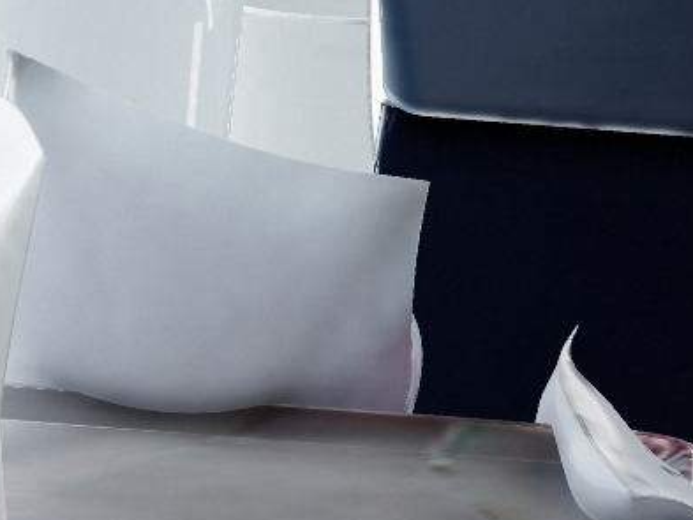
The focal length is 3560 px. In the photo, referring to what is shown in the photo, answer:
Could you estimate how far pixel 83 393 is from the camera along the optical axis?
816 millimetres

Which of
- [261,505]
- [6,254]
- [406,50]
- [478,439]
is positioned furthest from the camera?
[406,50]

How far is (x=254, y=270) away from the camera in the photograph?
2.567 feet

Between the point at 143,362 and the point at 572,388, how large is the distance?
0.10 m

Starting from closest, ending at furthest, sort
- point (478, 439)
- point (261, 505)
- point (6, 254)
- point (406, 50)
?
point (6, 254) → point (261, 505) → point (478, 439) → point (406, 50)

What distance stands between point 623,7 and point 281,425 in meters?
0.17

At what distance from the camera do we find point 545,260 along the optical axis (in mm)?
959

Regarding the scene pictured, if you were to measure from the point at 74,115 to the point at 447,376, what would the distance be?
8.63 inches

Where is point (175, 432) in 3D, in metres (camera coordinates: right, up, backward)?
(-0.039, -0.039, -0.804)

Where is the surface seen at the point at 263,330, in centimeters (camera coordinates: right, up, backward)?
(-1.8, -1.6, -79.3)

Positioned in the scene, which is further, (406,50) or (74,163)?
(406,50)

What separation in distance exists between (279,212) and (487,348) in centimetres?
20.2

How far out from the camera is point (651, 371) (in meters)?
0.96

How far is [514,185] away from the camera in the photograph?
0.96m

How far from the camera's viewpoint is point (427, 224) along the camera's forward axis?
0.96 metres

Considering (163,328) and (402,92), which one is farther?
(402,92)

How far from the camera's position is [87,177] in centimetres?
78.5

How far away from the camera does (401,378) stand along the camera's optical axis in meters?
0.83

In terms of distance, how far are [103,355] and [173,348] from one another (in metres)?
0.02

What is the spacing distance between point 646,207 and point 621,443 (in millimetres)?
198

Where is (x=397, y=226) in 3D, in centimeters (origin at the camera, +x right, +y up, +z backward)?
(1.1, 0.7, -78.2)

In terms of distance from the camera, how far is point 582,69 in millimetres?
927
